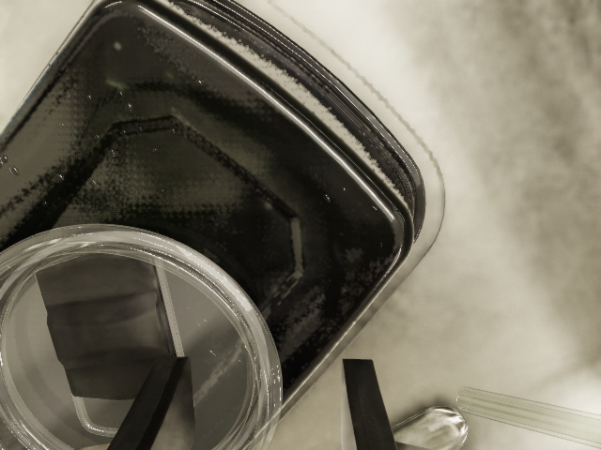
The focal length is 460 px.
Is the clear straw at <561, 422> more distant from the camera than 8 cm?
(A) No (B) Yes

(B) Yes

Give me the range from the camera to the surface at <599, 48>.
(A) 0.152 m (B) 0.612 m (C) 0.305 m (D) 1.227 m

(A) 0.152 m

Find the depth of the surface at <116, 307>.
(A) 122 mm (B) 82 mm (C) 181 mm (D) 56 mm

(A) 122 mm

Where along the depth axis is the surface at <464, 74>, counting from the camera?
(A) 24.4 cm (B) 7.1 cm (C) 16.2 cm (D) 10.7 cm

(C) 16.2 cm

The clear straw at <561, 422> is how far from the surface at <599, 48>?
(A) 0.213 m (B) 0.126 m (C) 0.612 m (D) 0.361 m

(B) 0.126 m

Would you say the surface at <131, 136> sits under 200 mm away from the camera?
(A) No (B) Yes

(B) Yes

